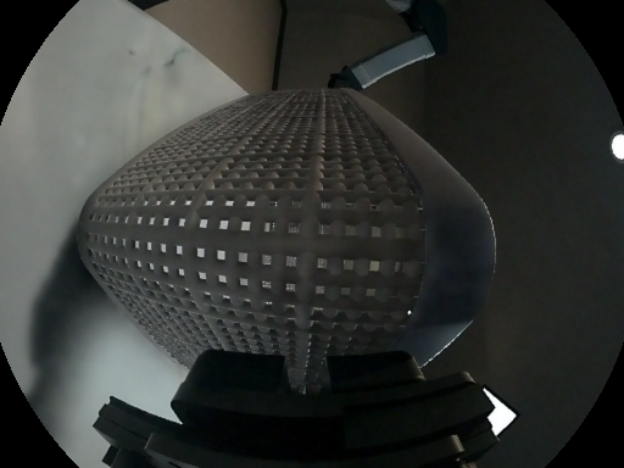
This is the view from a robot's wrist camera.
For this image, determine the depth of point (x=383, y=204). Answer: 4.5cm from the camera.
What's the depth of point (x=295, y=237) in this frame? Answer: That's 4.3cm.
Say the depth of the container @ (x=212, y=238). Answer: Roughly 4.5cm from the viewpoint.
does point (x=157, y=413) exceed 6cm in distance from the camera
(yes/no) Answer: Yes
distance point (x=157, y=413) and the container @ (x=212, y=238) Answer: Around 13.7cm, point to point.
Verify: point (x=96, y=324) has smaller depth from the camera than point (x=140, y=384). (yes/no) Answer: Yes
I'd like the distance from the camera to point (x=417, y=170). Answer: It's roughly 5.2cm from the lens.
